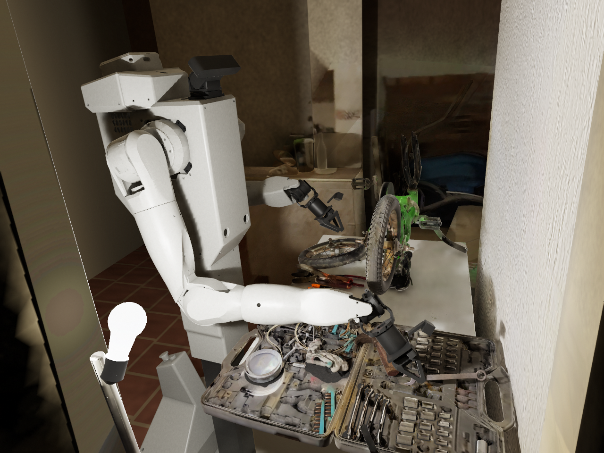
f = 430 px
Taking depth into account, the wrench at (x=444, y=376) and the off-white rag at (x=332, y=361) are 27.6 cm apart.
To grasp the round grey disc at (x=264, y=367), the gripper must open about 10.1 cm.
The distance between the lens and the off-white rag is 110.6 cm.
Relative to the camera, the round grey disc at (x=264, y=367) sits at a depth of 114.6 cm.
